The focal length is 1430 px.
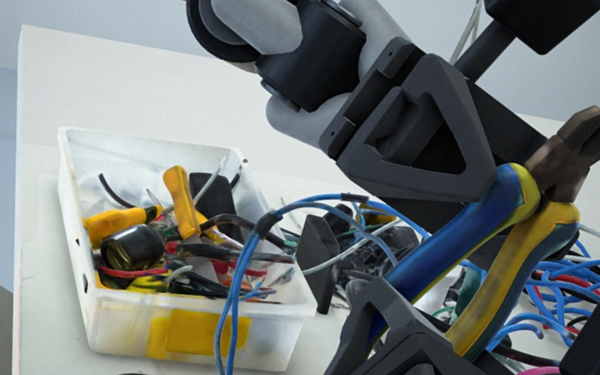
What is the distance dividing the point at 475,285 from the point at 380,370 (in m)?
0.385

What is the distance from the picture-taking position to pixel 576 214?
1.959ft

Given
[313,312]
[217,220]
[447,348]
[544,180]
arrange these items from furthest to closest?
[217,220] > [313,312] > [544,180] > [447,348]

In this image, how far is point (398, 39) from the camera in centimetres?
65.6

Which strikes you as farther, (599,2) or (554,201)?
(599,2)

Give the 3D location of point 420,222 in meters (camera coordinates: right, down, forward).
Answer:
(0.056, 0.016, 0.664)

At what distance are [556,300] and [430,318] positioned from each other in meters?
0.248

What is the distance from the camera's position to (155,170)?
46.24 inches

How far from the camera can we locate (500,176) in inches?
23.01

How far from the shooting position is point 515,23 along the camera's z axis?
0.672 metres

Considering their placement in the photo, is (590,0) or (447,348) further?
(590,0)

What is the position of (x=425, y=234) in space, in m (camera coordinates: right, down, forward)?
(0.082, 0.031, 0.935)

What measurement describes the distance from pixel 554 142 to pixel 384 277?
9.0 cm

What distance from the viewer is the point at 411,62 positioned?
66.0 cm

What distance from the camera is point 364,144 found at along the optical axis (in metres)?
0.636

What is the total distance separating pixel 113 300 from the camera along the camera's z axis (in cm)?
91.7

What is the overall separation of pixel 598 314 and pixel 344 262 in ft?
2.141
